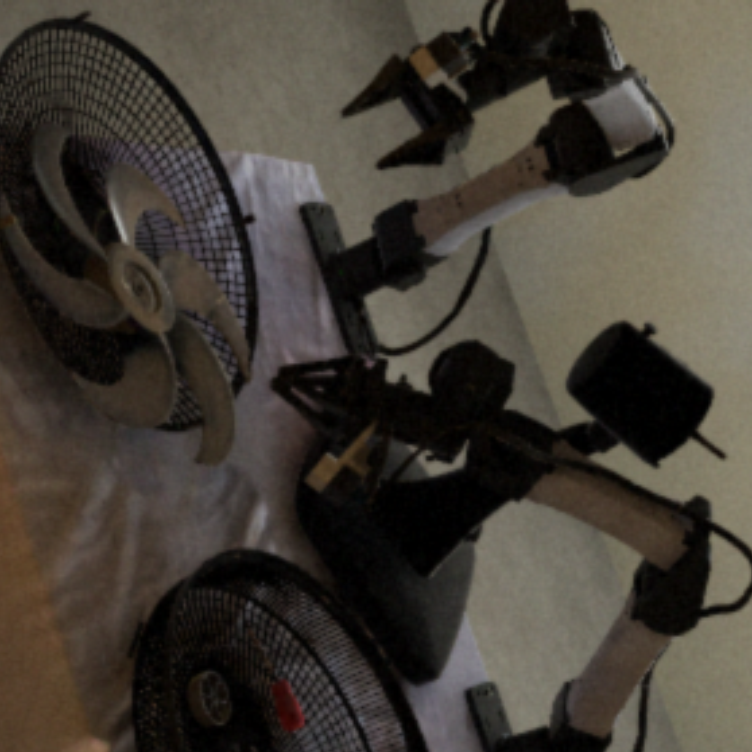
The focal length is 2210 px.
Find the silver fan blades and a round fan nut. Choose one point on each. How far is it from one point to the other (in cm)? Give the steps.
Silver fan blades: pixel (130, 292), depth ~ 219.9 cm
Round fan nut: pixel (216, 702), depth ~ 210.3 cm
Gap in the image plane ~ 40.4 cm
Depth gap = 219.9 - 210.3 = 9.6 cm
Straight-line distance = sqrt(gap in the image plane**2 + depth gap**2) = sqrt(40.4**2 + 9.6**2) = 41.5 cm
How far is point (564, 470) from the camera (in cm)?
228.1
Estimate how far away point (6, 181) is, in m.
2.148
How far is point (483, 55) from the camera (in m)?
2.136
